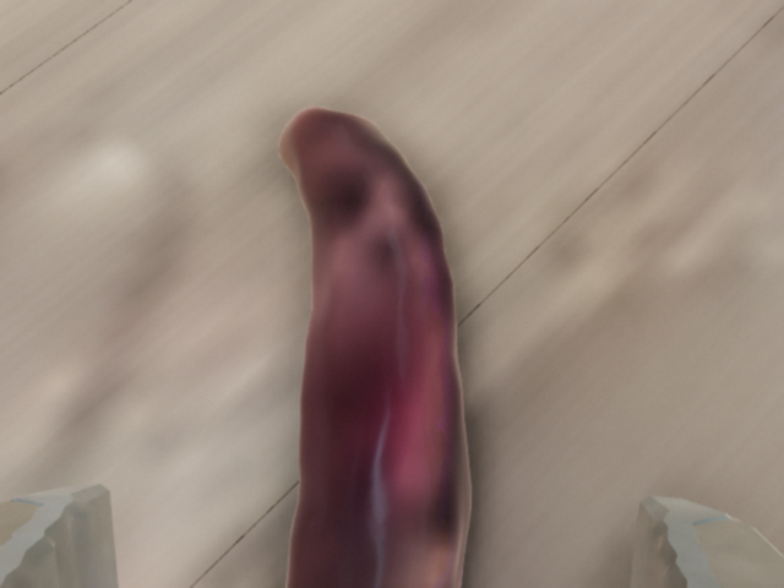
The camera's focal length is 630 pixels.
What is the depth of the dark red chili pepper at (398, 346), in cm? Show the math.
Physical size ≈ 3.4 cm
Edge pixels: (305, 348), (456, 346)
Size in pixels = √((456 − 305)² + (348 − 346)²) = 151 px
Distance = focal length × physical size ÷ size in pixels = 630 × 3.4 ÷ 151 = 14.2 cm
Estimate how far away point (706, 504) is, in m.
0.151
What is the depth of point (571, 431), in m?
0.157
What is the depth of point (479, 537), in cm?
15.0
